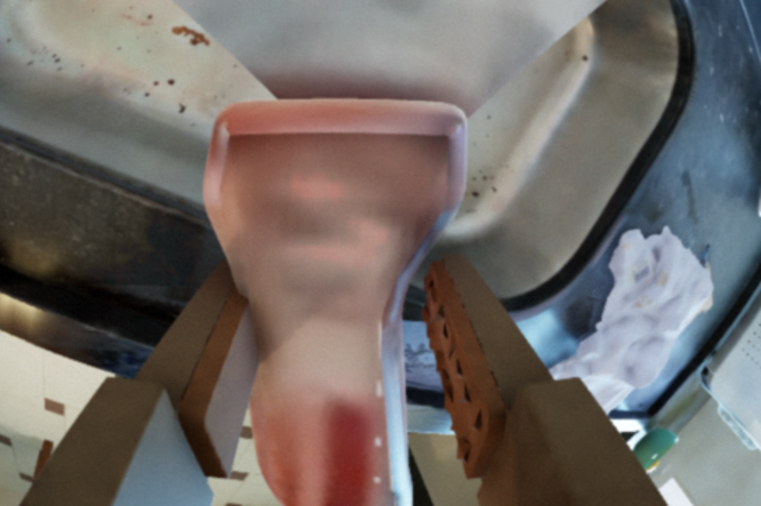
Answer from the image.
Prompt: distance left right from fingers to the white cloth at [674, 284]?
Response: Right 32.6cm.

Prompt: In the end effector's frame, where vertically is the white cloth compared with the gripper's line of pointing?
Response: Down 13.2cm.

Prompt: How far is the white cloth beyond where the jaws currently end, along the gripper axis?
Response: 20.1cm.

